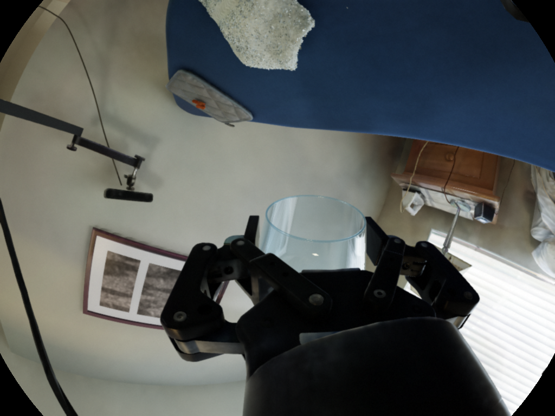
does the point at (x=129, y=249) sit closer to the lens than the white clothes iron @ (x=416, y=199) does
1: Yes
2: No
1

How far do you reckon the table lamp @ (x=458, y=261) is from the white clothes iron @ (x=416, y=199)?
1: 447 millimeters
2: 302 millimeters
3: 662 millimeters
1

Say the depth of the table lamp @ (x=458, y=261).
1: 1336 millimeters
2: 523 millimeters
3: 327 millimeters
4: 835 millimeters
4

Camera-to-small black box @ (x=481, y=215) range?
1: 678 millimeters
2: 2086 millimeters
3: 3660 millimeters
4: 1189 millimeters
1

What's the spatial distance between the small black box @ (x=481, y=215) and the point at (x=391, y=405)?
1: 804 millimeters
2: 1127 millimeters
2

